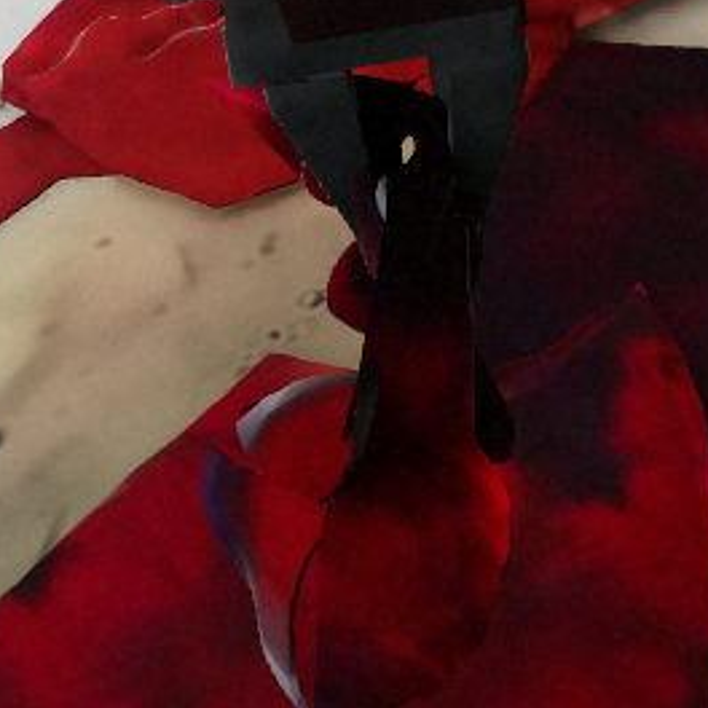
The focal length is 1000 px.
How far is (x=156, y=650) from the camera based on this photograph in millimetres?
339

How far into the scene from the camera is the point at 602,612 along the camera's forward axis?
32.1cm

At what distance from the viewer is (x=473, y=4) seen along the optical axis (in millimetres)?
169

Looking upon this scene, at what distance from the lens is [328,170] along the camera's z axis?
9.42 inches

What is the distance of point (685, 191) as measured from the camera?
0.429m

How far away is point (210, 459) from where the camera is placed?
26.2cm

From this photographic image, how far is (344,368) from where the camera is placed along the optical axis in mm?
398

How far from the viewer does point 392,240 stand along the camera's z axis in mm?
223

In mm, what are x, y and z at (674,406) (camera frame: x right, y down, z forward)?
(114, 17, 360)

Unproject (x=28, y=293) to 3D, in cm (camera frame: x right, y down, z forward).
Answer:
(-14.6, -3.0, 46.0)

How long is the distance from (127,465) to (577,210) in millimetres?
213

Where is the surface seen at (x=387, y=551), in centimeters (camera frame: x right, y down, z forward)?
(0.8, 4.2, 23.8)

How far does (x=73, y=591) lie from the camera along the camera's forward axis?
14.16 inches
